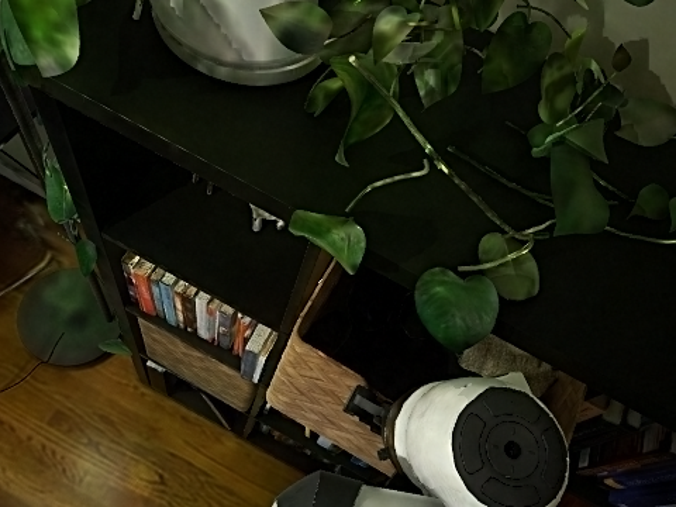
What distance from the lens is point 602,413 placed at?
2.541 ft

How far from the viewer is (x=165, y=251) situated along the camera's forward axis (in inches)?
39.35

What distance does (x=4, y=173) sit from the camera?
2143mm

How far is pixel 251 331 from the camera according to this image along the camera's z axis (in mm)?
1144

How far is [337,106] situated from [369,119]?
128 millimetres

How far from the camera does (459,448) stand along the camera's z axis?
348mm

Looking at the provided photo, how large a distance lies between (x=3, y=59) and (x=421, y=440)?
0.88 m

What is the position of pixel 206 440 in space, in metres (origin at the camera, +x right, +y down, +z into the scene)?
(-0.417, 0.590, 1.920)

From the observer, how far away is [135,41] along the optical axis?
27.77 inches

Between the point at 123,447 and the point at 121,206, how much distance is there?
1122 millimetres

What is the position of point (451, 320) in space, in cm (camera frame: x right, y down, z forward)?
(11.8, 7.0, 63.8)

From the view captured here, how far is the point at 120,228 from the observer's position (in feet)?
3.28

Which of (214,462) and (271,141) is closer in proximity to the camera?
(271,141)

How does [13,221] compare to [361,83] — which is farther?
[13,221]

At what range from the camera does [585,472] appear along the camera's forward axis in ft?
3.13

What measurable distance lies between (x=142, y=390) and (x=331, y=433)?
4.118ft

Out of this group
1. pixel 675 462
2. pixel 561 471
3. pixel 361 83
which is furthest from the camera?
pixel 675 462
